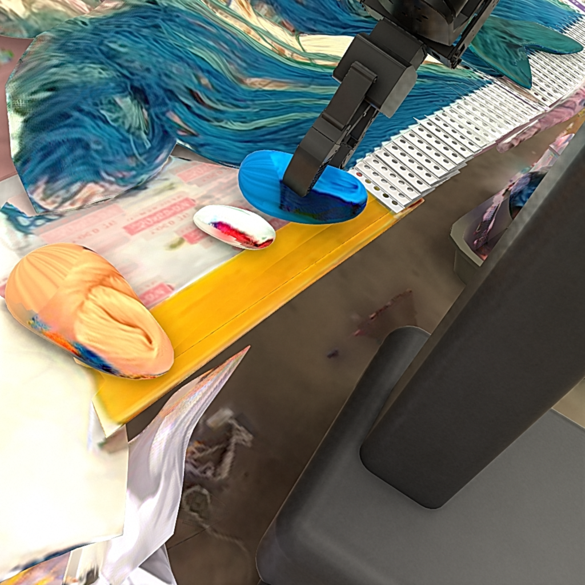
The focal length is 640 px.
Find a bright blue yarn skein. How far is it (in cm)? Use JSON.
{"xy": [331, 188], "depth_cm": 59.8}
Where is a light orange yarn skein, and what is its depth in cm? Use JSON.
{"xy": [107, 329], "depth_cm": 46.7}
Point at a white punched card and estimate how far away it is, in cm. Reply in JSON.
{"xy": [363, 163], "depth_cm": 73.4}
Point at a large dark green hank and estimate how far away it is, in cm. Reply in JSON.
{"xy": [495, 45], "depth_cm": 91.5}
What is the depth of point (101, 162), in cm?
58.7
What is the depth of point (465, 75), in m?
0.88
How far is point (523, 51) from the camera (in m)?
0.93
